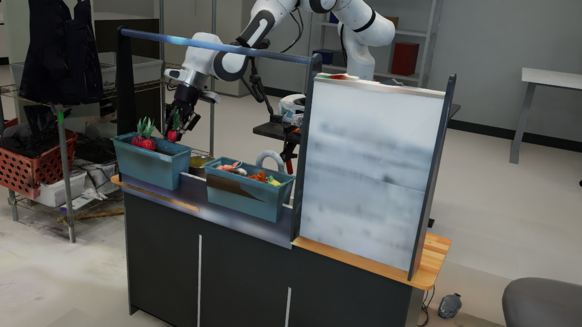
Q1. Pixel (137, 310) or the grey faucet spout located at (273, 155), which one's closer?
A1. grey faucet spout located at (273, 155)

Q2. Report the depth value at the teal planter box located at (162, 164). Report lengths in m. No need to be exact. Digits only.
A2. 1.4

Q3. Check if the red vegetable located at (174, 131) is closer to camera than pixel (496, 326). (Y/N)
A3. Y.

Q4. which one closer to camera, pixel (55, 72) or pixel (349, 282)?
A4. pixel (349, 282)

